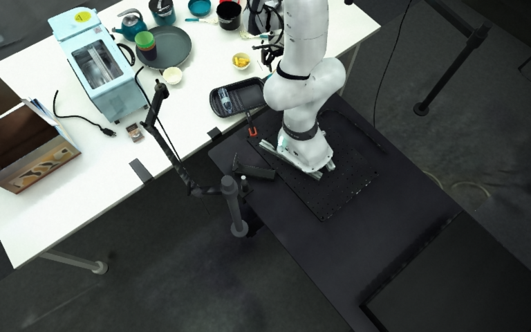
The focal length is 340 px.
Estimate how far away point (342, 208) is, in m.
1.266
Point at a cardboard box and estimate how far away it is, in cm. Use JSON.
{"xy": [37, 145], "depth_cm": 138.7}
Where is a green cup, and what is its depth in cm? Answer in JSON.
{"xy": [148, 40], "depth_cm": 151.2}
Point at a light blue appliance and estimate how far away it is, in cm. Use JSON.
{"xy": [114, 102], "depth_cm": 132.2}
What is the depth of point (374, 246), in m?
1.209
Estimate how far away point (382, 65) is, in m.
2.541
